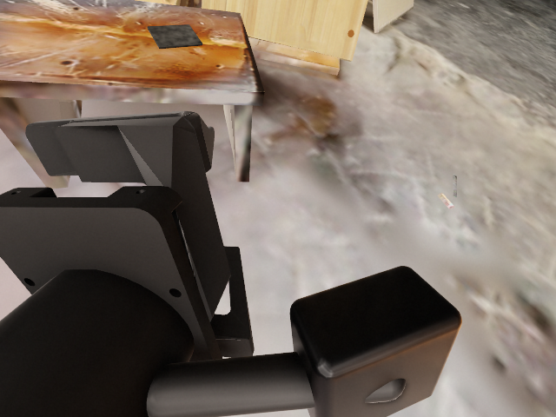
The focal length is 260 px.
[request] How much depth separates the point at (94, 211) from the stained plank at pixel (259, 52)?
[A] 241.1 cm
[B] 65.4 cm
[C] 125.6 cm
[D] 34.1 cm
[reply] B
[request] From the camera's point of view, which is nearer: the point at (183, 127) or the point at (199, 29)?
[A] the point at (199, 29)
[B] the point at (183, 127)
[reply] B
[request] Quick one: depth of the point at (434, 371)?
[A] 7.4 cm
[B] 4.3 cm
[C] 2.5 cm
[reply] A
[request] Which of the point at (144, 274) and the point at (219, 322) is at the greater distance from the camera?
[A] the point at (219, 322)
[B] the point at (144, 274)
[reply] A
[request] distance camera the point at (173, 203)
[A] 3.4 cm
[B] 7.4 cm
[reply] B
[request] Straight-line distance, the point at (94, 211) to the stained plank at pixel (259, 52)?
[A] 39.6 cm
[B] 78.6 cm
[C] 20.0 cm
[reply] B
